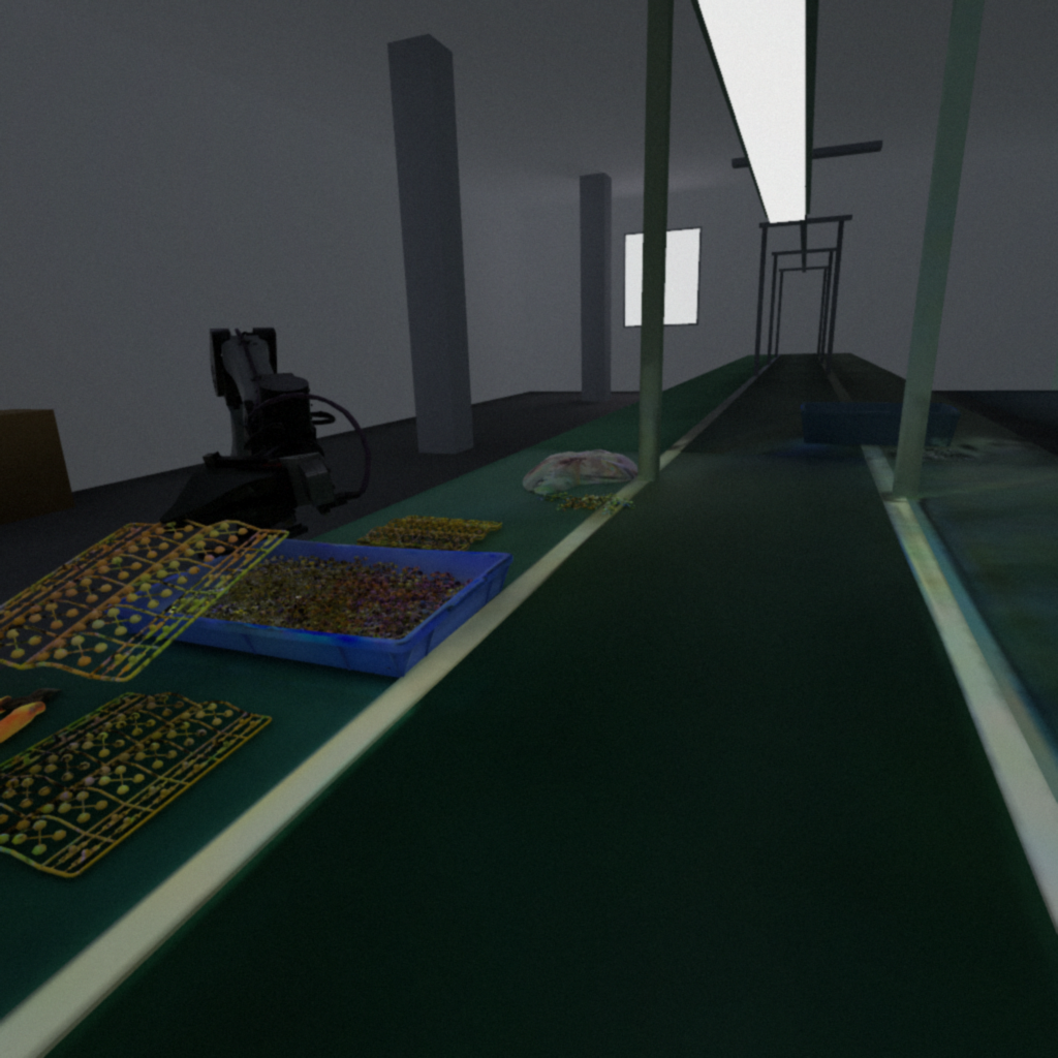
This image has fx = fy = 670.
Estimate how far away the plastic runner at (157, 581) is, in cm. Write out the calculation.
Actual span ≈ 22.5 cm
Edge pixels: (22, 670), (247, 523)
Span in the image = √((247 − 22)² + (670 − 523)²) = 269 px
Depth = focal length × actual span ÷ span in the image = 670 × 22.5 ÷ 269 = 56.0 cm
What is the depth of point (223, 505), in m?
0.71
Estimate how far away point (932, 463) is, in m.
1.89
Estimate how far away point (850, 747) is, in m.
0.61
